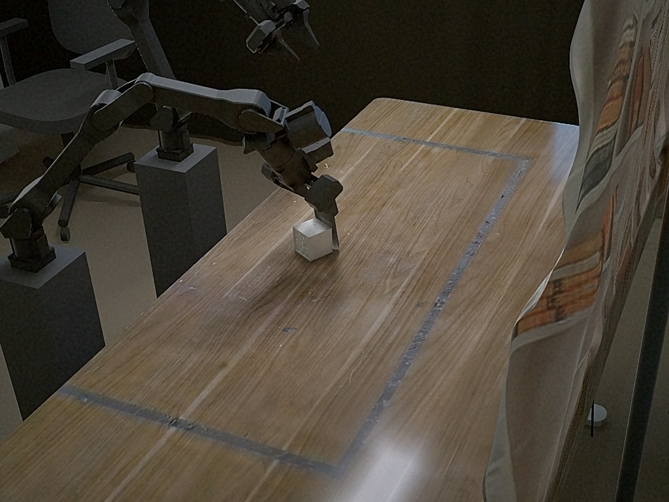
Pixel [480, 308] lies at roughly 5 ft from the camera.
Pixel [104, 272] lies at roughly 11 ft from the camera.
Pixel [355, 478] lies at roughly 4 ft from the camera.
